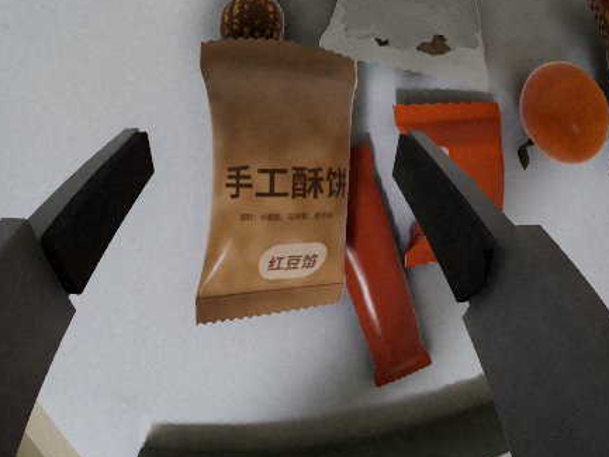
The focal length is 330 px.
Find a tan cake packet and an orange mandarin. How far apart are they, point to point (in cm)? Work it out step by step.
Tan cake packet: pixel (293, 144), depth ≈ 8.1 cm
Orange mandarin: pixel (571, 117), depth ≈ 8.6 cm
Difference in the image plane ≈ 10.9 cm
Depth difference = 8.6 − 8.1 = 0.5 cm
Distance = √(difference in the image plane² + depth difference²) = √(10.9² + 0.5²) = 10.9 cm
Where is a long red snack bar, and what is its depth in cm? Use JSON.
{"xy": [374, 300], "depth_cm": 12.4}
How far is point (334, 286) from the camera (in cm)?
10.6
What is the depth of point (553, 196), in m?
0.130
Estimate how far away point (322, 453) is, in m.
0.145
